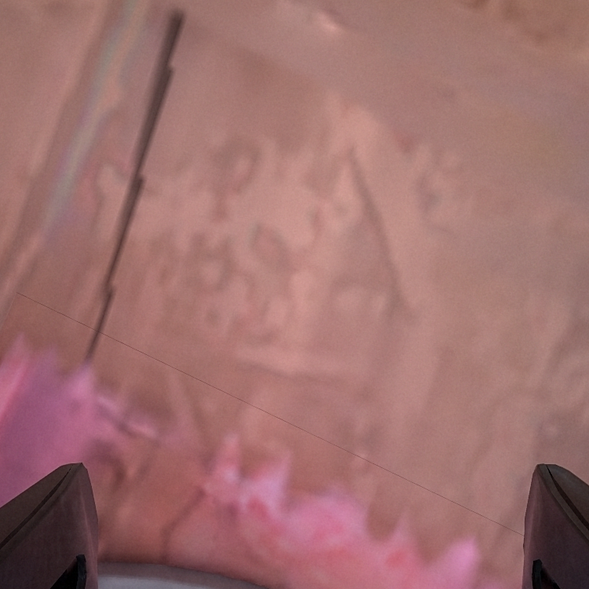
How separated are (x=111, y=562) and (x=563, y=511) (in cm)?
19.0

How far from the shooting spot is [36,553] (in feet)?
0.261

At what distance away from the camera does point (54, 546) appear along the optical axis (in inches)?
3.32

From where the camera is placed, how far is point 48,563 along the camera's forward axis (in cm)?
8.3

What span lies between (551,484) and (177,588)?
6.56 inches

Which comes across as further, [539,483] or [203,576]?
[203,576]

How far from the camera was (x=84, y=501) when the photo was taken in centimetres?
9.8

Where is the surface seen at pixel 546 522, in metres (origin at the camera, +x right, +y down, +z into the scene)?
(0.030, 0.028, 0.087)

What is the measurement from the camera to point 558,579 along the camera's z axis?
82mm

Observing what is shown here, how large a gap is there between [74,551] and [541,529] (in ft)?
0.189

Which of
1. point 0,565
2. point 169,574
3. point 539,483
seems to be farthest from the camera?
point 169,574

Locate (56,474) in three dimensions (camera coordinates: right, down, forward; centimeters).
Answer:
(-3.1, 2.4, 9.5)

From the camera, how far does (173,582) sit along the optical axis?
22.7 cm

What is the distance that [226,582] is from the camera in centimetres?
23.3

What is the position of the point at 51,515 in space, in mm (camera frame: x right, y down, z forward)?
(-28, 26, 84)

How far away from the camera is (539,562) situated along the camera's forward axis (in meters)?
0.090

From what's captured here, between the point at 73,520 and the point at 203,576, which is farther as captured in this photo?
the point at 203,576

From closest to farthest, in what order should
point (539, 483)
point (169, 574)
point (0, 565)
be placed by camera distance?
point (0, 565)
point (539, 483)
point (169, 574)

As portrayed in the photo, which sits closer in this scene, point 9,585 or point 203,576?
point 9,585

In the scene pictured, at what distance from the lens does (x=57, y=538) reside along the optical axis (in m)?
0.085
